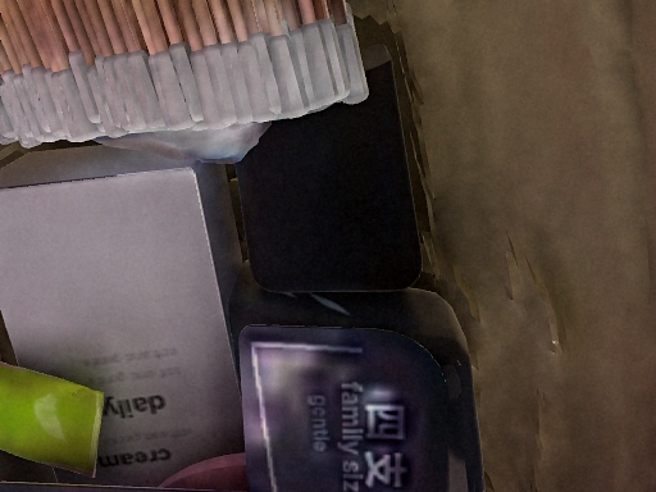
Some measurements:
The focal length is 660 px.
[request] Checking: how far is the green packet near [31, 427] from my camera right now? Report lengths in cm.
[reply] The camera is 14 cm from the green packet near [31, 427].
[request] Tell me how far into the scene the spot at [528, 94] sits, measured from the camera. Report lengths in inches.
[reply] Around 5 in.
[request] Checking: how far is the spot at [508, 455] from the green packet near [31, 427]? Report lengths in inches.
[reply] ~4 in
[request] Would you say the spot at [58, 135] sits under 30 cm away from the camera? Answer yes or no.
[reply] yes
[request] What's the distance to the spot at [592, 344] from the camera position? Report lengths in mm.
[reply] Depth: 133 mm.
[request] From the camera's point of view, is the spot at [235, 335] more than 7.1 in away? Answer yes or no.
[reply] no
